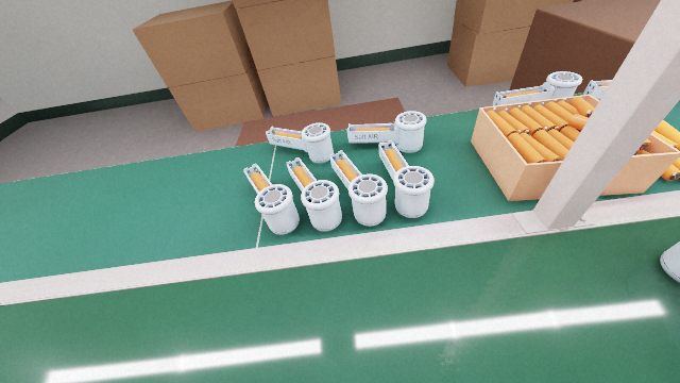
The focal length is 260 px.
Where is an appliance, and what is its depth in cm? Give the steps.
Pixel: (285, 211)
Edge pixels: (255, 204), (291, 192)
Size in the image = √((291 - 255)² + (204 - 192)²) = 38 px
Actual size ≈ 5.4 cm
Distance = focal length × actual size / size in the image = 260 × 5.4 / 38 = 36.9 cm
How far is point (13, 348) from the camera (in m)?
0.341
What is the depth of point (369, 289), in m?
0.332
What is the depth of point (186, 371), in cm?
29.5
